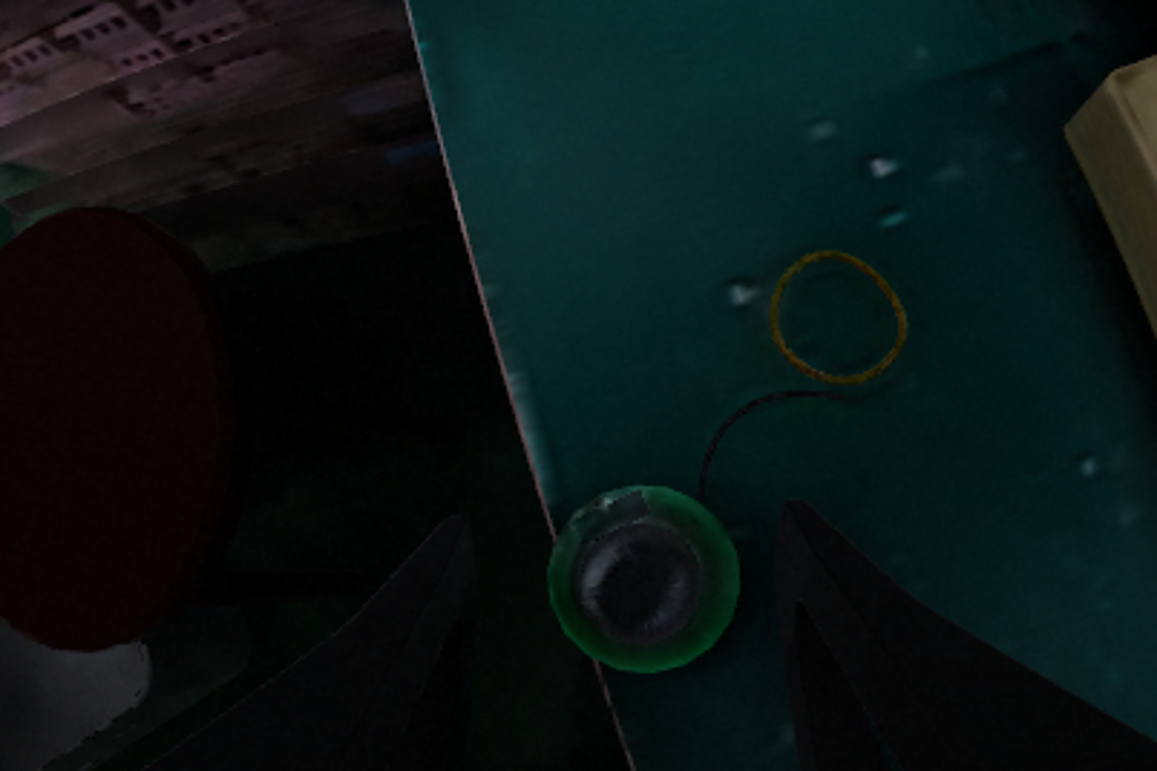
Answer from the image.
(1) Ignore everything else; how wide is the round green speaker at (649, 602), in cm? Round it.
Solution: 3
(2) Find the distance between the round green speaker at (649, 602) and the dark red disc at (67, 415). In cm, please. Round it.
Solution: 49
(3) What's the z-distance of the round green speaker at (649, 602) from the camera, in cm? Round it.
Solution: 11
